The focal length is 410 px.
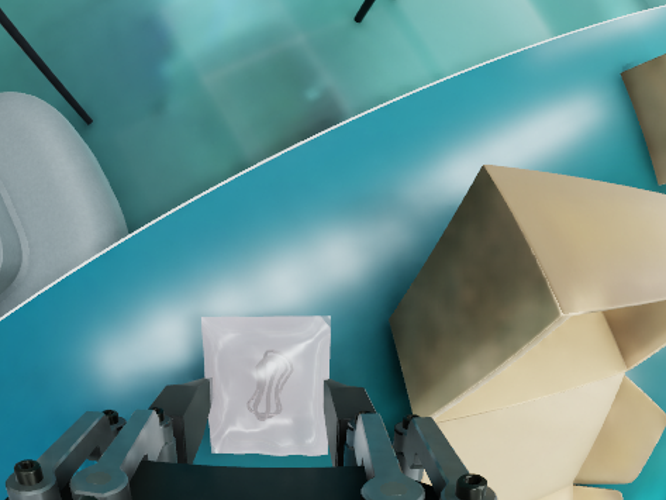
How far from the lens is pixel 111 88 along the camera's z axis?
831 millimetres

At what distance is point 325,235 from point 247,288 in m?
0.044

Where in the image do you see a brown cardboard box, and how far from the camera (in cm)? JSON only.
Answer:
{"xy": [510, 372], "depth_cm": 19.3}

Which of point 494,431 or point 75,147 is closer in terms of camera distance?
point 494,431

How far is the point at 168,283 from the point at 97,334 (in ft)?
0.137

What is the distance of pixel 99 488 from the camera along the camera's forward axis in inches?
2.07

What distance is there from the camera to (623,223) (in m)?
0.126

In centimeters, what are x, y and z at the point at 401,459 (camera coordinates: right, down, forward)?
(2.0, 5.6, 9.9)

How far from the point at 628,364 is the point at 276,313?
0.224m

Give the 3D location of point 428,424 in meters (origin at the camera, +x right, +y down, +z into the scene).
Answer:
(0.023, 0.041, 0.089)

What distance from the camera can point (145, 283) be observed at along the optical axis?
0.169m

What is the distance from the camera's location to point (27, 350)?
15.0 cm

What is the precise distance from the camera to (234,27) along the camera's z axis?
919mm

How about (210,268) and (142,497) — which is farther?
(210,268)

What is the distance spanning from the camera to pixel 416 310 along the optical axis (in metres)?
0.170

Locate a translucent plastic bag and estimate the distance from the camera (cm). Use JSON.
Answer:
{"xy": [286, 359], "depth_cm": 15.0}

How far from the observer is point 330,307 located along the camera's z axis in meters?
0.192

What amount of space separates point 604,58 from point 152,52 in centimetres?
95.0

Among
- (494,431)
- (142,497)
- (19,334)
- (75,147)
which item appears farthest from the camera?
(75,147)
